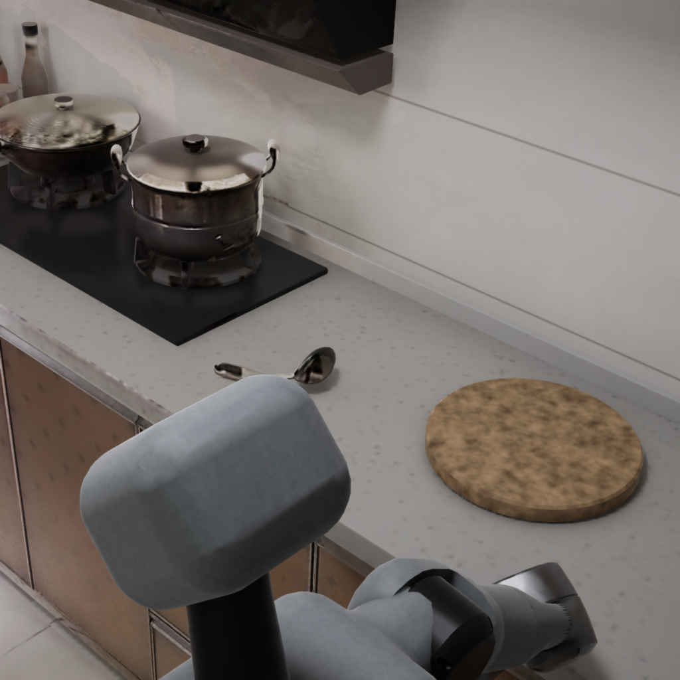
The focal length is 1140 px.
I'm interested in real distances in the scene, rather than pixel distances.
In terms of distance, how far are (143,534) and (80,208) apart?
1781 millimetres

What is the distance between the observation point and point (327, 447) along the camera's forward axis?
0.759 meters

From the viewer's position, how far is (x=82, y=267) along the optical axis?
7.171 feet

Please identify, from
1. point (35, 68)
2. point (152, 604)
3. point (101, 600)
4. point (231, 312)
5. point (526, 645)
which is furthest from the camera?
point (35, 68)

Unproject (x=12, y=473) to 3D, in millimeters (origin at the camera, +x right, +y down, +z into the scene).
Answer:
(-677, 276, 2357)

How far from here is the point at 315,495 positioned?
0.740 m

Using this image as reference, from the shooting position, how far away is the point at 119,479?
2.374 ft

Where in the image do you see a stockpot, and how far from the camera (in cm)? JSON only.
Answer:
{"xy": [202, 174], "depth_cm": 205.0}

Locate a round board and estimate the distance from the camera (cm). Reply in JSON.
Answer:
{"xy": [554, 431], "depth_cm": 176.5}

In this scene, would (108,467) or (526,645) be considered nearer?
(108,467)

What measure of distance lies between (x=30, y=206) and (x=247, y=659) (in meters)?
1.766

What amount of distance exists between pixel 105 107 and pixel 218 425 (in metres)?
1.858

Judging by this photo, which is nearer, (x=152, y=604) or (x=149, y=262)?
(x=152, y=604)

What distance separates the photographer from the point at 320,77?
1969 mm

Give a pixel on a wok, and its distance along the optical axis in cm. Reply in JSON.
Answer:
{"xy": [77, 123], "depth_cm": 235.8}

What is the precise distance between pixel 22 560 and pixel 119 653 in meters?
0.333

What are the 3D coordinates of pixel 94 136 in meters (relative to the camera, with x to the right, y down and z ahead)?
(-0.501, -0.416, 2.330)

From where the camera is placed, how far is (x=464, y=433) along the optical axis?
1750mm

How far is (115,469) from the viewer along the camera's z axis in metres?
0.732

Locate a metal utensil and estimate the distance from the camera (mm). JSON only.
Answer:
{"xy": [313, 372], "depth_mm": 1866}

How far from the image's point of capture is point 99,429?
6.658 feet
